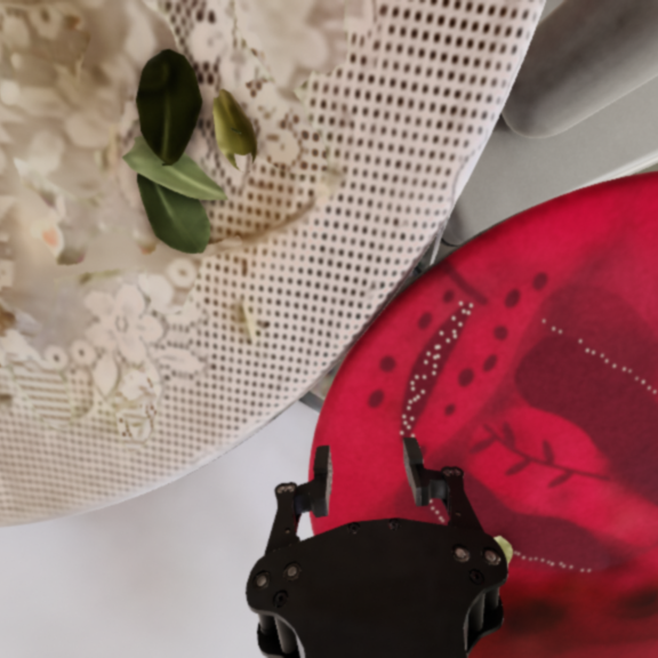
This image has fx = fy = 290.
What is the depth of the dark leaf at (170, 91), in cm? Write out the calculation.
True size ≈ 6.2 cm
Edges: (156, 155), (179, 53)
Size in pixels = √((179 − 156)² + (155 − 53)²) = 105 px
Depth = focal length × true size / size in pixels = 290 × 6.2 / 105 = 17.1 cm
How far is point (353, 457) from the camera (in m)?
0.24
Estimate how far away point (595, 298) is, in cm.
20.2
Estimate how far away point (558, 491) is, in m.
0.24
